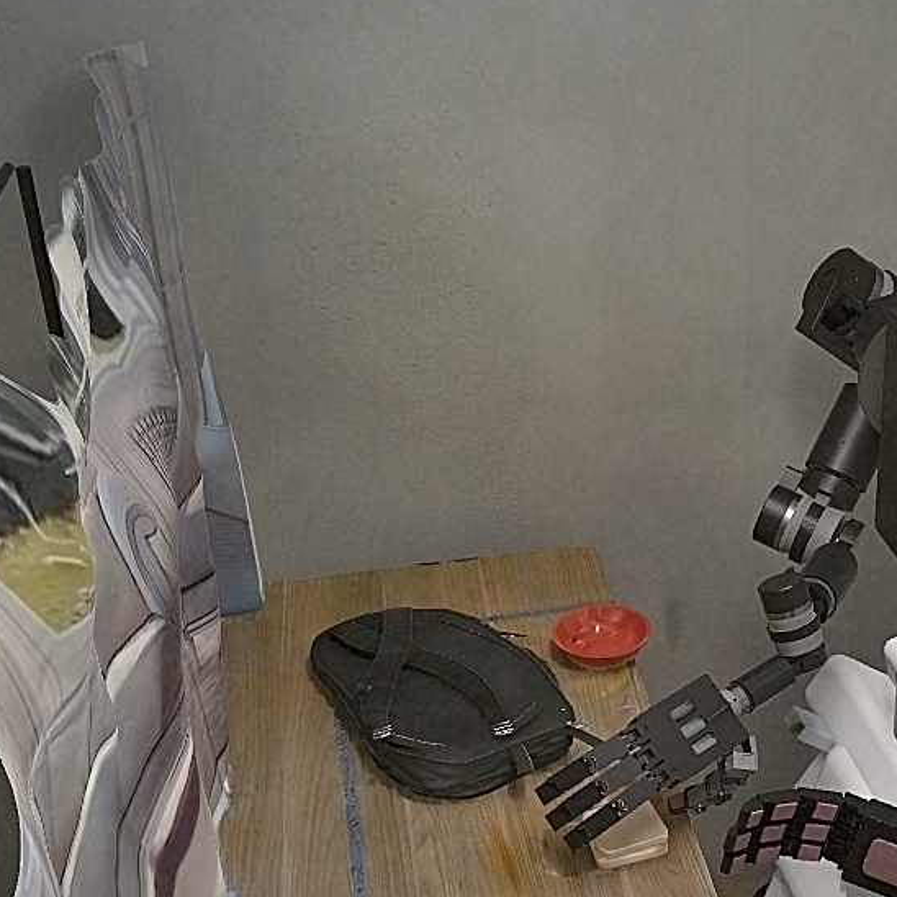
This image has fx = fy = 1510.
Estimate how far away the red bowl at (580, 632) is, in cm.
250.6
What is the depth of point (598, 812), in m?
1.99
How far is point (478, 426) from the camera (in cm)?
268.8
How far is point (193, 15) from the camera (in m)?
2.26
